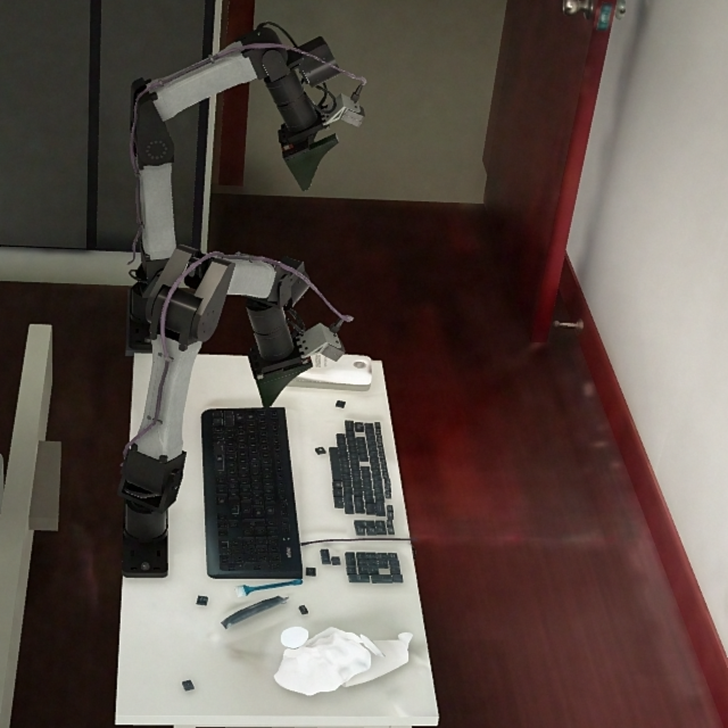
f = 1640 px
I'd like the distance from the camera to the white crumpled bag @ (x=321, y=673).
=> That's 231 cm.
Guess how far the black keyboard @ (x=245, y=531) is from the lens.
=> Close to 258 cm.
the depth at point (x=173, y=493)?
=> I'd estimate 250 cm.
